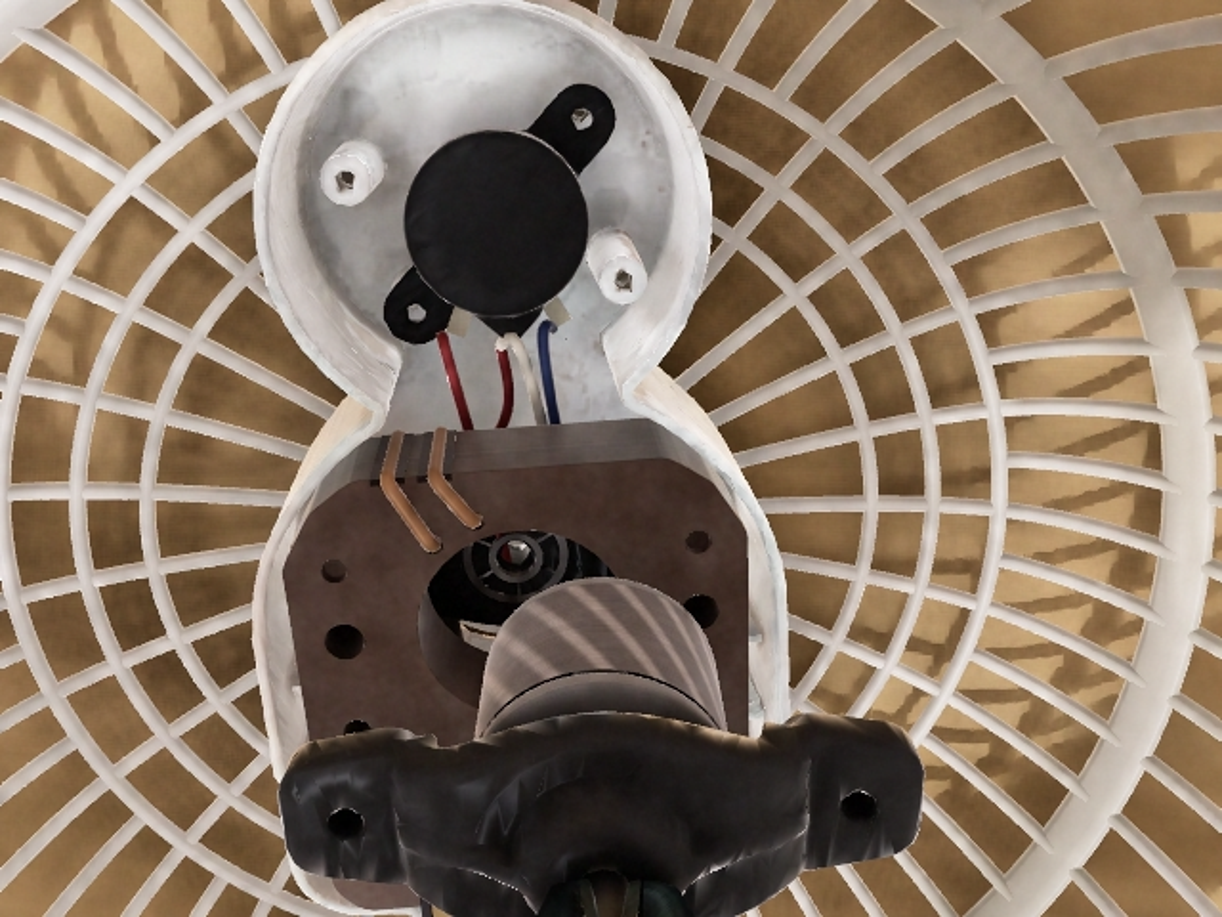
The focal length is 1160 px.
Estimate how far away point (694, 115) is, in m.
0.155
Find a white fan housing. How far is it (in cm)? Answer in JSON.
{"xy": [405, 58], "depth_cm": 15.2}
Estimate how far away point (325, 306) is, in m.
0.154
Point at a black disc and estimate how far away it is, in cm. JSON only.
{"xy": [482, 205], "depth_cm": 14.5}
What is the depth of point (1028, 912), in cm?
17.6
